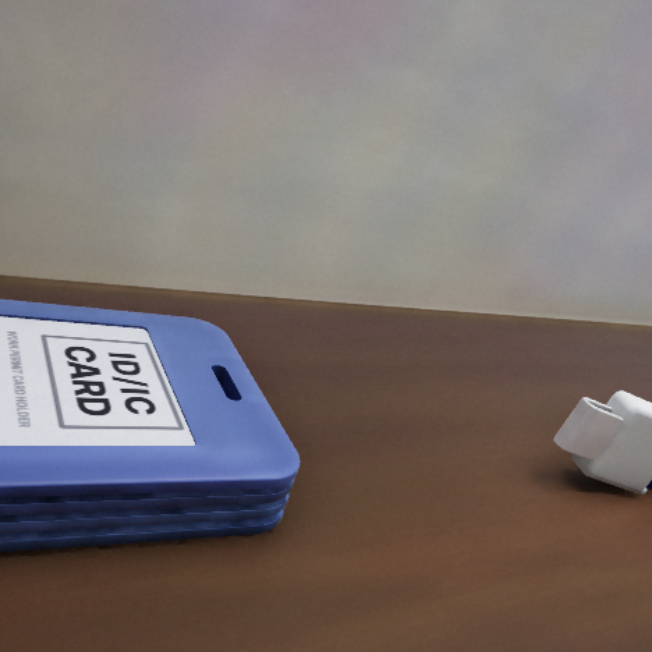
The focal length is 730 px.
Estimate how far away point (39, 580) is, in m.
0.122
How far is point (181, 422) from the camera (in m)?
0.149
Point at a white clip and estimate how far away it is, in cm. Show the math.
Location: (624, 436)
Opposite edges: (592, 477), (647, 401)
Apparent size = sqrt((647 - 592)^2 + (477 - 401)^2) = 94 px
Actual size: about 2.6 cm
Distance from the camera = focal length * actual size / apparent size = 730 * 2.6 / 94 = 20.2 cm
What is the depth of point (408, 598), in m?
0.147
